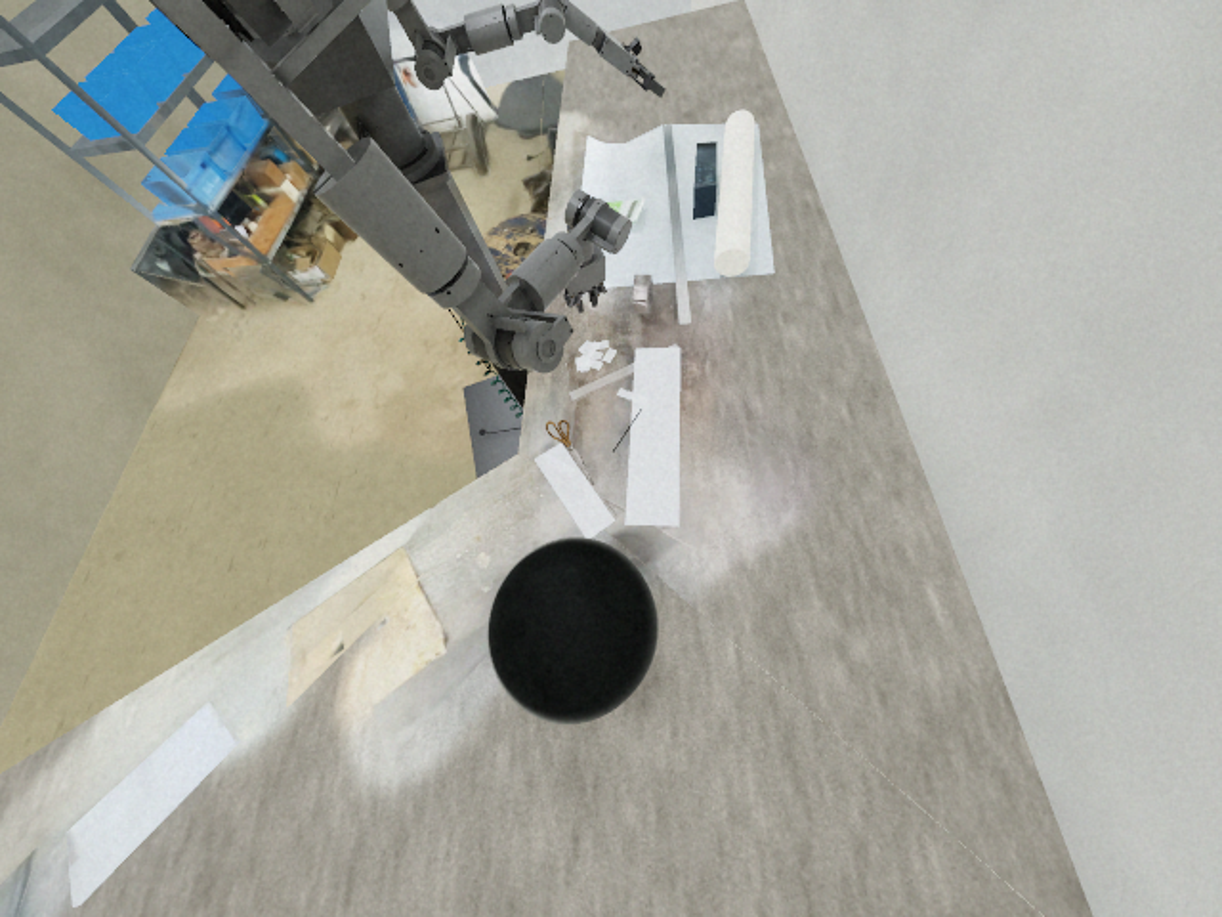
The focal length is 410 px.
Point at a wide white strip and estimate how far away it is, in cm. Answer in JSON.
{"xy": [650, 503], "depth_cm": 91.1}
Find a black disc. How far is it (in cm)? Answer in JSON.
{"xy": [562, 646], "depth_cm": 70.0}
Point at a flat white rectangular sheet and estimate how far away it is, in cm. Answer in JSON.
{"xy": [590, 514], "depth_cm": 92.2}
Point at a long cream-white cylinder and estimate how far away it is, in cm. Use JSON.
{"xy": [736, 214], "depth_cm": 109.8}
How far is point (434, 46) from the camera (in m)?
0.952
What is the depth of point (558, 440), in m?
1.008
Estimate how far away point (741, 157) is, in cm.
118.8
